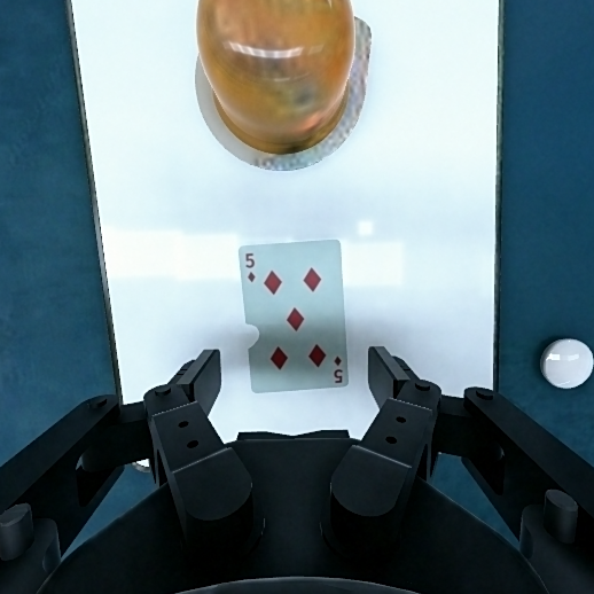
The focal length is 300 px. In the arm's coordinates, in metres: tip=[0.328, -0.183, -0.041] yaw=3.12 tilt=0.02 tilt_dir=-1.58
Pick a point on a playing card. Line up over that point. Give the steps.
Playing card: pixel (290, 335)
Where the gripper would land: (294, 350)
Error right in the picture ≈ -0.002 m
Error up in the picture ≈ 0.009 m
Picture right, in the arm's axes = (cos(yaw), sin(yaw)) = (cos(3.12), sin(3.12)) = (-1.000, 0.022)
Picture up, in the arm's axes = (-sin(yaw), cos(yaw)) = (-0.022, -1.000)
Move = error right · picture right + error up · picture up = -0.002 · (-1.000, 0.022) + 0.009 · (-0.022, -1.000) = (0.002, -0.009) m
Goal = tip + move = (0.328, -0.183) + (0.002, -0.009) = (0.330, -0.192) m
Distance to move = √(0.002² + (-0.009)²) = 0.009 m
Lined up before the move (within 0.02 m)? 0.009 < 0.02, so yes
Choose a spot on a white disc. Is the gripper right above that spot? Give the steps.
White disc: pixel (561, 359)
Where the gripper would land: (294, 350)
Error right in the picture ≈ 0.152 m
Error up in the picture ≈ -0.007 m
Picture right, in the arm's axes = (cos(yaw), sin(yaw)) = (cos(3.12), sin(3.12)) = (-1.000, 0.022)
Picture up, in the arm's axes = (-sin(yaw), cos(yaw)) = (-0.022, -1.000)
Move = error right · picture right + error up · picture up = 0.152 · (-1.000, 0.022) + (-0.007) · (-0.022, -1.000) = (-0.152, 0.010) m
Goal = tip + move = (0.328, -0.183) + (-0.152, 0.010) = (0.176, -0.173) m
Distance to move = √((-0.152)² + 0.010²) = 0.152 m
Lined up (within 0.02 m)? 0.152 ≥ 0.02, so no
